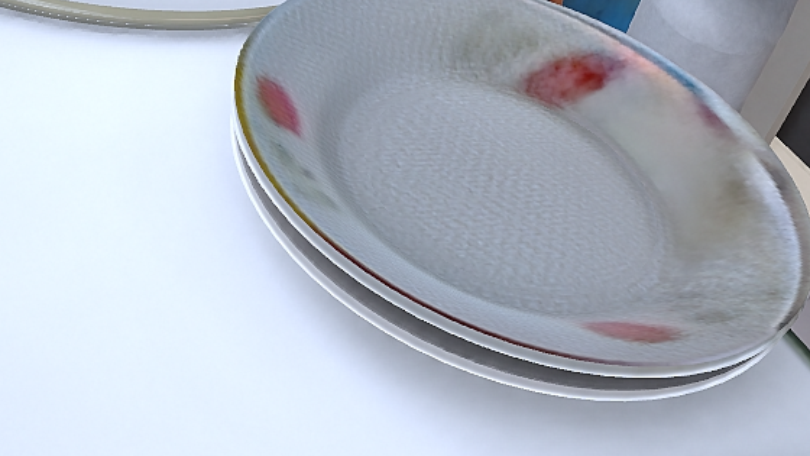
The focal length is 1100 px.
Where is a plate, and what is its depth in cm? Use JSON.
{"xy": [567, 139], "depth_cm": 41.5}
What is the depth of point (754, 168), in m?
0.40
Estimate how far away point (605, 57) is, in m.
0.45
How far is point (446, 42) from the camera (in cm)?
43.2
